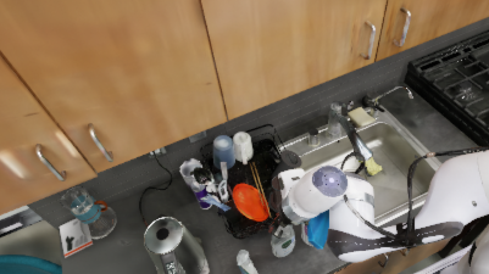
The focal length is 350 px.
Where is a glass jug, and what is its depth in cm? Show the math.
Position in the image: (93, 212)
Opposite edges: (67, 191), (109, 233)
Apparent size = √((109 − 67)² + (233 − 191)²) = 59 px
Physical size ≈ 21.3 cm
Distance from the camera = focal length × physical size / apparent size = 350 × 21.3 / 59 = 126.4 cm
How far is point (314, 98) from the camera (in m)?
1.466
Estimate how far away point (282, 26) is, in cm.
77.0
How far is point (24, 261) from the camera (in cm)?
132.9
